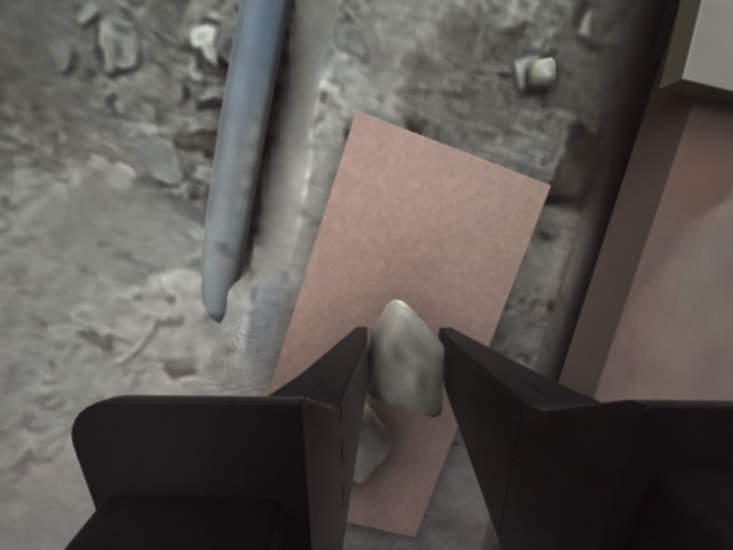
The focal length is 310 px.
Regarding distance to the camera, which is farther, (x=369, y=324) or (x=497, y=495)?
(x=369, y=324)

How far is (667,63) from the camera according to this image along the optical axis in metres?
0.115

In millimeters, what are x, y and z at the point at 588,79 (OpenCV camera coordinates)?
(106, -94, 149)

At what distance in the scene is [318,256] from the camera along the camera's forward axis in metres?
0.143

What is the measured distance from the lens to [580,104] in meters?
0.150

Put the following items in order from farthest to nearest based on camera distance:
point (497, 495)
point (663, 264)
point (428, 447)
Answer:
point (428, 447), point (663, 264), point (497, 495)

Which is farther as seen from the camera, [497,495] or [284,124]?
[284,124]

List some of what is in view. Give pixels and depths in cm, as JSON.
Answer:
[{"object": "blue pipe", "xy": [215, 262], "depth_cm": 14.2}, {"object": "grey stone", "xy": [391, 361], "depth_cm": 9.7}]

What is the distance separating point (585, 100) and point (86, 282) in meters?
0.257

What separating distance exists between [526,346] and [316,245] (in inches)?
4.77

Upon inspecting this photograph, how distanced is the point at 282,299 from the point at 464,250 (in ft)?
0.299

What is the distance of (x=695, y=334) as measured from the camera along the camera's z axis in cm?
13.7

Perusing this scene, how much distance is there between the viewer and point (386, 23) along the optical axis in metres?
0.137

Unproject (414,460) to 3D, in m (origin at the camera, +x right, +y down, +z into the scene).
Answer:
(0.025, 0.097, 0.162)

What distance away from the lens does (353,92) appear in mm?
140

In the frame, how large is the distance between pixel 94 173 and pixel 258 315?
0.102 meters

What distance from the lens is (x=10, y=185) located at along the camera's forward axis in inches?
5.60

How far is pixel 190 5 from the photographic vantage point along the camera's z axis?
14.0 centimetres
